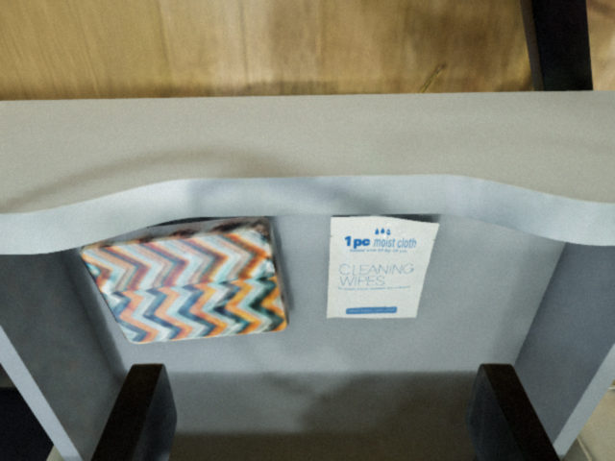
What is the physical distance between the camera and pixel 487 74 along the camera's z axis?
79.4 cm

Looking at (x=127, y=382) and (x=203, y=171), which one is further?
(x=203, y=171)

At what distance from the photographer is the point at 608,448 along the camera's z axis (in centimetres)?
95.4

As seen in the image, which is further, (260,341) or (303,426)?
(303,426)

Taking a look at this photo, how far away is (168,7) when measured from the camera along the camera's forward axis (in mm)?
728

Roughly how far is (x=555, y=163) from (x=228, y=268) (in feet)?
0.543

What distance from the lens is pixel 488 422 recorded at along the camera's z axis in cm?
9.4

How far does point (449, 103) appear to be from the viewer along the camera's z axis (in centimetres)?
20.2

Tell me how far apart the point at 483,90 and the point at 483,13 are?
133 millimetres

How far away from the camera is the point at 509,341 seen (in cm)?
30.5

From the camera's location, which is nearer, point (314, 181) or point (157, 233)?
point (314, 181)

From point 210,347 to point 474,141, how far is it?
223mm

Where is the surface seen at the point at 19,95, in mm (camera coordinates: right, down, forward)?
(-533, -250, 814)

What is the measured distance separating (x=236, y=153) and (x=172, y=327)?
15.2cm

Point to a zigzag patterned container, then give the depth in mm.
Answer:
(215, 270), 245 mm

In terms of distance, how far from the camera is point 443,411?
355 mm

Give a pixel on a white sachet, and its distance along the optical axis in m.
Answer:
(375, 254), 0.255 m

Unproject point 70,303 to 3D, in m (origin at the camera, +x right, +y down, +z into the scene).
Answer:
(-0.144, 0.044, 0.266)

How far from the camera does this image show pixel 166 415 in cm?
9.9
